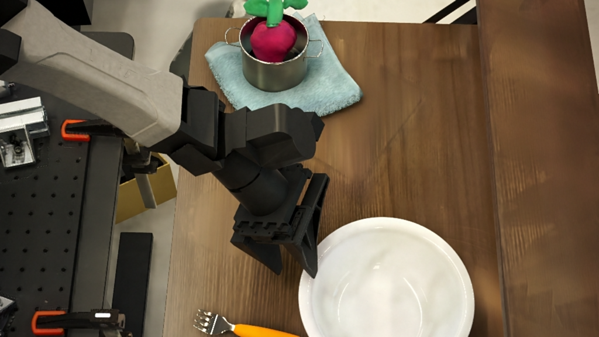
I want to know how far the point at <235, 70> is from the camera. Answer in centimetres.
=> The point at <235, 70> sits 127 centimetres from the camera.
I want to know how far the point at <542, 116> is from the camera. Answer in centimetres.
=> The point at <542, 116> sits 112 centimetres from the camera.
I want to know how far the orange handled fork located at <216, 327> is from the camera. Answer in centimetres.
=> The orange handled fork located at <216, 327> sits 111 centimetres from the camera.
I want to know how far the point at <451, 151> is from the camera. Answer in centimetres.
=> The point at <451, 151> sits 124 centimetres from the camera.
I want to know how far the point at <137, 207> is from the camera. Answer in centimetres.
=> The point at <137, 207> sits 190 centimetres from the camera.
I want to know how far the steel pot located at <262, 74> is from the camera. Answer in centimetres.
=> The steel pot located at <262, 74> sits 122 centimetres from the camera.
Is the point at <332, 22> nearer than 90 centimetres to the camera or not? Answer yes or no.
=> no
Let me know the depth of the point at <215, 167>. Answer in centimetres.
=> Measured from the camera, the point at <215, 167> is 93 centimetres away.
